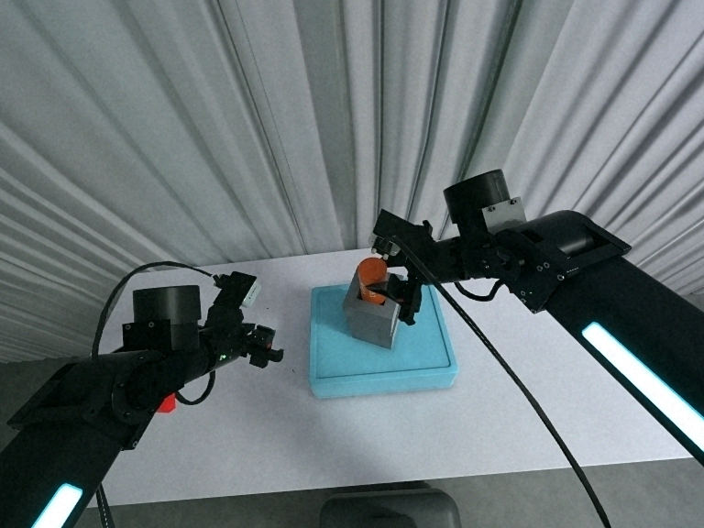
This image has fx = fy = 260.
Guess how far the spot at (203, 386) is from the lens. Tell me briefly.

I'd estimate 64.9cm.

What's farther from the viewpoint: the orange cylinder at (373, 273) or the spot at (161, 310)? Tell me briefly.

The orange cylinder at (373, 273), it's more distant.

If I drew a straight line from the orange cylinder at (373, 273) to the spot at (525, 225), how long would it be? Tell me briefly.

approx 22.0cm

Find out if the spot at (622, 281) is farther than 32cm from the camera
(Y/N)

N

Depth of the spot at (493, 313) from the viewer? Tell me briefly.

Roughly 69.4cm from the viewpoint.

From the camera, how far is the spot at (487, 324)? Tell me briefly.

67.9cm from the camera.

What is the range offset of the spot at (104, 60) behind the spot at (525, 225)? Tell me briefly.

The spot at (104, 60) sits 20.3cm further back.

